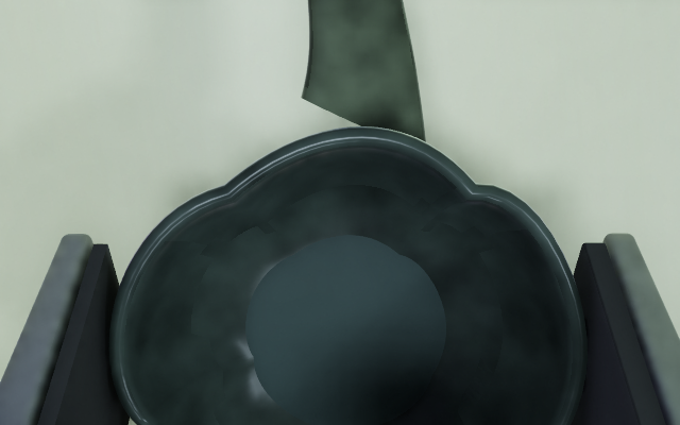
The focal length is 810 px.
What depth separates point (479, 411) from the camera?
0.414 feet

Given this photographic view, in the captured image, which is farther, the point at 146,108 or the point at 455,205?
the point at 146,108

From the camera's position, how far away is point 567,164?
6.89 inches

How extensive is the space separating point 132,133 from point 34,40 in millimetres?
28

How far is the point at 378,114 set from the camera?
11.3cm

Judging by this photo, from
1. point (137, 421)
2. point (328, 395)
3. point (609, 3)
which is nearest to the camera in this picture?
point (137, 421)

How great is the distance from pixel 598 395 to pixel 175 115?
0.350ft

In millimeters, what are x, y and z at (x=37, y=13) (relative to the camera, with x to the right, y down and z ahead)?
(-64, -42, 170)

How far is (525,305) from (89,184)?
102mm

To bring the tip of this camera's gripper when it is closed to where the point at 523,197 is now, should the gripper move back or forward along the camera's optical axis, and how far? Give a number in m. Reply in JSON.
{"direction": "forward", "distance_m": 0.053}

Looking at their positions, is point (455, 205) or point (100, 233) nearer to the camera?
point (455, 205)

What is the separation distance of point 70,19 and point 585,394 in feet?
0.41

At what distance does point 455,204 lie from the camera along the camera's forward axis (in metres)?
0.11

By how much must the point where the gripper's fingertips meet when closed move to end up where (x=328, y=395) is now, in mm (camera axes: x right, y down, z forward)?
(-3, 16, 9)

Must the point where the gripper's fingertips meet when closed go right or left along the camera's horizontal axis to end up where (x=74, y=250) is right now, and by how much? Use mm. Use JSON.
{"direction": "left", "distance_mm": 38}

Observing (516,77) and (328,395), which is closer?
(328,395)

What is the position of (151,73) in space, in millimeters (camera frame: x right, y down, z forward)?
(-40, -30, 172)

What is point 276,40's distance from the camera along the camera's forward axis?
0.17m

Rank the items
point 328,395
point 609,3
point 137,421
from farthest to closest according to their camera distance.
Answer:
1. point 609,3
2. point 328,395
3. point 137,421

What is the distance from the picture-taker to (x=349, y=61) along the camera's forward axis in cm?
11.4

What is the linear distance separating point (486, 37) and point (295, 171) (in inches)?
2.98

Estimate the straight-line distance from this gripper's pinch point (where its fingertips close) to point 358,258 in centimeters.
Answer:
0.9

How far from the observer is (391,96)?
0.373ft

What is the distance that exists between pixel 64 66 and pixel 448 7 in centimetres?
8.2

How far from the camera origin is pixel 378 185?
12.0 cm

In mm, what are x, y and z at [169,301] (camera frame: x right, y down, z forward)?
(-25, 13, 119)

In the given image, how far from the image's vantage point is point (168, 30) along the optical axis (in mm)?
170
